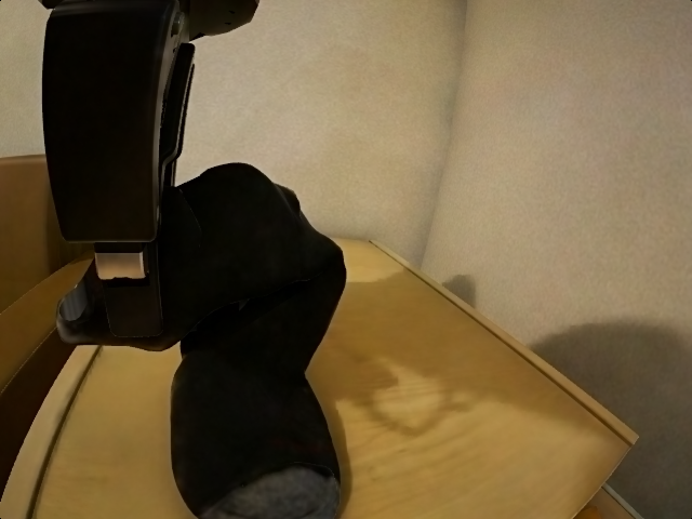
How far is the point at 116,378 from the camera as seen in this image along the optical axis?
133 mm

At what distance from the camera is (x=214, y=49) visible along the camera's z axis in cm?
39.1

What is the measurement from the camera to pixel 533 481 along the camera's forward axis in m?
0.11

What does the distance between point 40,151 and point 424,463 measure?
0.75 meters

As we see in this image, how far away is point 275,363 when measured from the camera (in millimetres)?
131

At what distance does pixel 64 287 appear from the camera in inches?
10.32

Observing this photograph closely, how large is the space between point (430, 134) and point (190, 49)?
0.56 meters

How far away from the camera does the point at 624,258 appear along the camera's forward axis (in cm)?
22.7

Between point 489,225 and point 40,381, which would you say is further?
point 489,225

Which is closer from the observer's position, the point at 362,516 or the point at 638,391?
the point at 362,516

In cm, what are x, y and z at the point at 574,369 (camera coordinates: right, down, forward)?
(28.2, 13.5, 27.3)

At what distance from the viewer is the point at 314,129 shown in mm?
492

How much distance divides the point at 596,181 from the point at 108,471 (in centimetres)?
49.0

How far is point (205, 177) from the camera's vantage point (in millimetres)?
100

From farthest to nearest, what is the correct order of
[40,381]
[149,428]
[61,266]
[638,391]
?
[61,266], [638,391], [40,381], [149,428]

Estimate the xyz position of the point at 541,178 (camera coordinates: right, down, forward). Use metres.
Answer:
(0.277, -0.114, 0.349)

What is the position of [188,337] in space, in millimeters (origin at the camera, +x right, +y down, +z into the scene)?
(-67, 33, 111)

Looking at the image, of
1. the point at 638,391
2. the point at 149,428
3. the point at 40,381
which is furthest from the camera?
the point at 638,391

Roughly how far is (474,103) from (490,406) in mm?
530

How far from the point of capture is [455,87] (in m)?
0.53

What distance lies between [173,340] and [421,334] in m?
0.22

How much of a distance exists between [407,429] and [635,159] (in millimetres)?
362
